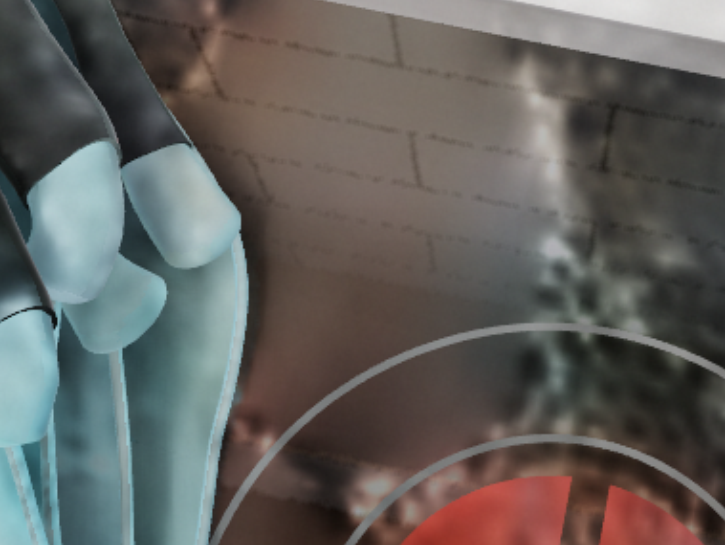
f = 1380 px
Prompt: What's the z-distance of pixel (x=251, y=456) from the camera?
Response: Around 17.9 centimeters.

Prompt: How far is pixel (x=171, y=463) from where the picture was taken?
Response: Roughly 17.7 centimeters.

Prompt: Is pixel (x=109, y=245) or pixel (x=699, y=125) the nearer one?
Response: Going with pixel (x=109, y=245).

Prompt: Pixel (x=251, y=20) and pixel (x=115, y=285): which of them is farther from the lens?
Response: Pixel (x=251, y=20) is farther.

Prompt: What is the distance between the camera and pixel (x=230, y=278)?
Response: Around 18.2 centimeters.

Prompt: how far away is pixel (x=251, y=456) from pixel (x=115, y=285)
Response: About 2.9 centimeters.

